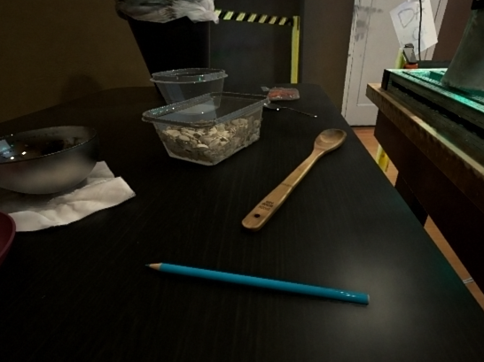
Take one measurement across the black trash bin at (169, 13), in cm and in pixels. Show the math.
Real size ≈ 25.1 cm
Edge pixels: (132, 32), (218, 17)
Size in the image = √((218 − 132)² + (32 − 17)²) = 87 px
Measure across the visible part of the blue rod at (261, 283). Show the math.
Real size ≈ 17.3 cm
Edge pixels: (146, 265), (369, 300)
Size in the image = √((369 − 146)² + (300 − 265)²) = 226 px
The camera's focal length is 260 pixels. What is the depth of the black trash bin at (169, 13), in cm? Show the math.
Depth = focal length × real size / size in the image = 260 × 25.1 / 87 = 75.0 cm
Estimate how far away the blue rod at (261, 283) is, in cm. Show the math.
Depth = focal length × real size / size in the image = 260 × 17.3 / 226 = 19.9 cm
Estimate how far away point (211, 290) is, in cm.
19.5
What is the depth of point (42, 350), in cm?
16.0
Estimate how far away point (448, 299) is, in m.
0.184
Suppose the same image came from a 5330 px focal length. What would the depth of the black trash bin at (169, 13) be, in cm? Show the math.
Depth = focal length × real size / size in the image = 5330 × 25.1 / 87 = 1537.7 cm
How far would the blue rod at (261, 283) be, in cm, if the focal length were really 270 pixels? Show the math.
Depth = focal length × real size / size in the image = 270 × 17.3 / 226 = 20.7 cm
